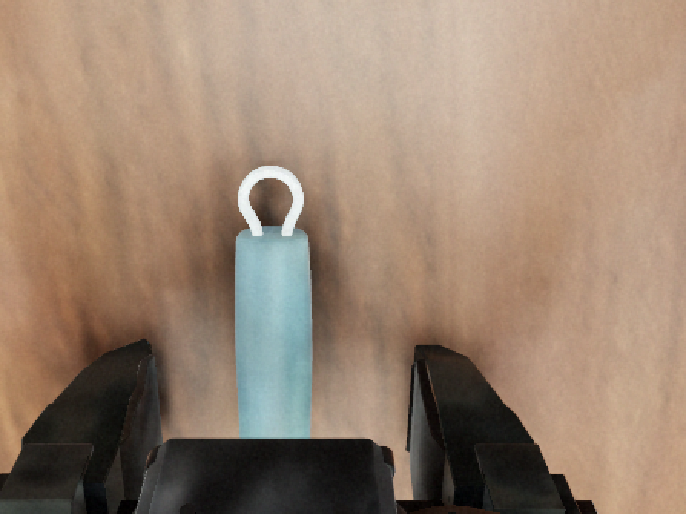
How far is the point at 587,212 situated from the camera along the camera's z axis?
0.499 feet

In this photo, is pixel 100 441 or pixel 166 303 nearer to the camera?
pixel 100 441

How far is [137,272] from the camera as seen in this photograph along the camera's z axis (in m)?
0.156

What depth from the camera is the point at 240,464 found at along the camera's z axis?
0.303ft

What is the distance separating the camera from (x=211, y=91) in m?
0.140

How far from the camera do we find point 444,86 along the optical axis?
0.461 ft

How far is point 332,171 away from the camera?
0.147 metres

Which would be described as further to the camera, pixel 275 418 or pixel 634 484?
pixel 634 484

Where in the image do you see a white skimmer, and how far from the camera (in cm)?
(283, 269), 14.3 cm

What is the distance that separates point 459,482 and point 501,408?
2.1cm

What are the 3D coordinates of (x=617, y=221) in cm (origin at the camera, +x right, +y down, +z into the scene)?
(5.0, -0.6, 15.3)

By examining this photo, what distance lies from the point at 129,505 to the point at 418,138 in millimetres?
77

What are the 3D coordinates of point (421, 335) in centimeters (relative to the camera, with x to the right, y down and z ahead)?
(1.5, 1.5, 16.4)

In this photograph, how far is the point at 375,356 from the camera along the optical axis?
0.166 m

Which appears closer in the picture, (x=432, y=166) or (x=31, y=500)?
(x=31, y=500)

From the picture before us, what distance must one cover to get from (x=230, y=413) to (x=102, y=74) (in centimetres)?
7.3

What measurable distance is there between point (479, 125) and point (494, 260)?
0.088ft

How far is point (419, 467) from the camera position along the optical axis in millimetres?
148
